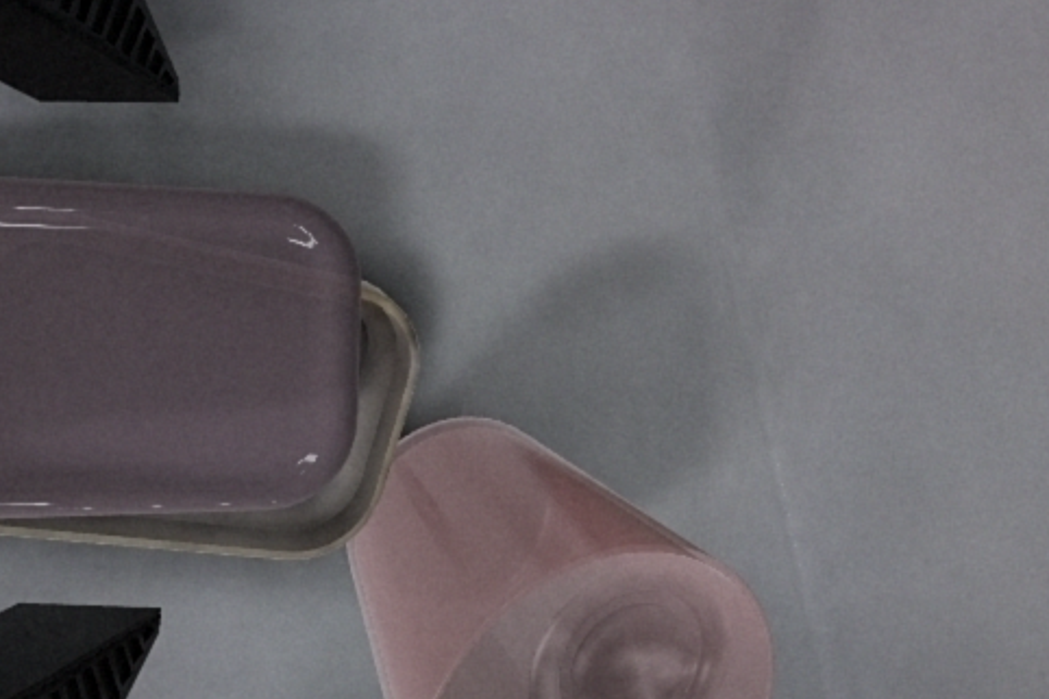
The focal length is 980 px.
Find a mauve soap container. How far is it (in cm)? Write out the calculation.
Location: (244, 395)
Edge pixels: (97, 181), (97, 516)
Apparent size = 516 − 181 = 335 px
True size ≈ 6.6 cm
Depth = focal length × true size ÷ apparent size = 980 × 6.6 ÷ 335 = 19.3 cm
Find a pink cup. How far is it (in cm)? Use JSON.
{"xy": [560, 610], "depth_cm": 26.8}
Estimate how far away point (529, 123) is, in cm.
25.3
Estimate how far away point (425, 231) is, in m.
0.25
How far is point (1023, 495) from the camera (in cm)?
23.4
